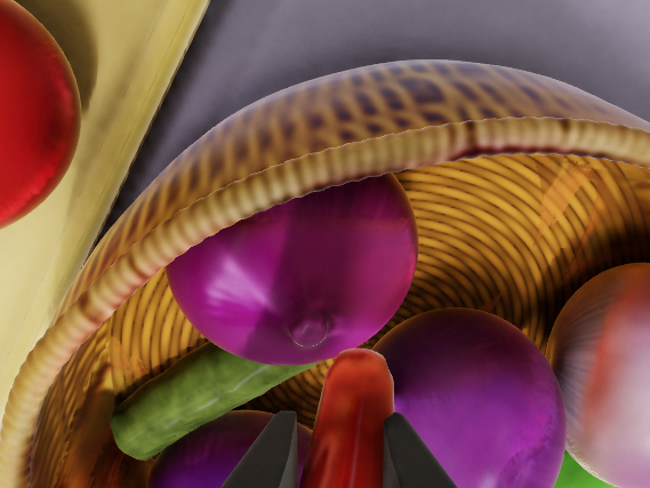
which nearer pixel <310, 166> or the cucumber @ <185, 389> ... pixel <310, 166>
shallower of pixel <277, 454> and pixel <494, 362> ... pixel <277, 454>
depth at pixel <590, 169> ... 9.7 in
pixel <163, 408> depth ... 10.0 in
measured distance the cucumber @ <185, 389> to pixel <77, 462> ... 1.8 in
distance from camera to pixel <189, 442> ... 10.1 in
